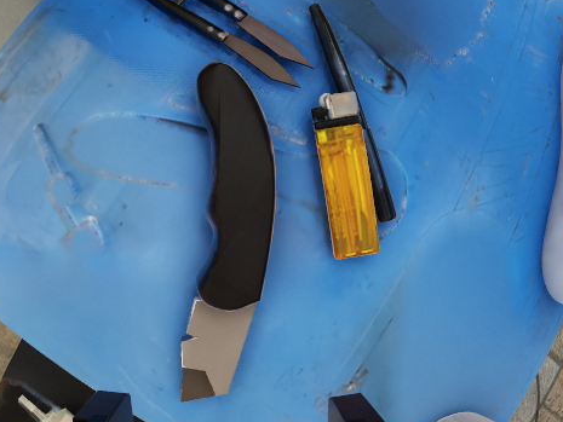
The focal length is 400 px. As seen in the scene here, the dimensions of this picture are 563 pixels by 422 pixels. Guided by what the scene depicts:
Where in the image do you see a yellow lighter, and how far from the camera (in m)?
(338, 113), 0.188 m

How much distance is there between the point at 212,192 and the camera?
0.171m

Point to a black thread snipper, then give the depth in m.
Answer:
[231, 13], 0.186 m

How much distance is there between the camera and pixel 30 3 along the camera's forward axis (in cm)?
40.6

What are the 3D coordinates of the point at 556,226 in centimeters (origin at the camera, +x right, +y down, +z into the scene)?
(19.5, 1.0, 23.3)

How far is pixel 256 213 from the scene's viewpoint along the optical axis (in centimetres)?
17.3

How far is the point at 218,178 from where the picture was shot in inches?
6.71

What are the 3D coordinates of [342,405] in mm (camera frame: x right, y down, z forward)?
(15, 46, 85)

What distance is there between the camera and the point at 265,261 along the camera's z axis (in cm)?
17.5

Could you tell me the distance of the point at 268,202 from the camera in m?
0.175

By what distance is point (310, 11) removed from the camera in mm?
201

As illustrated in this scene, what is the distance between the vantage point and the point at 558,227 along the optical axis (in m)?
0.231
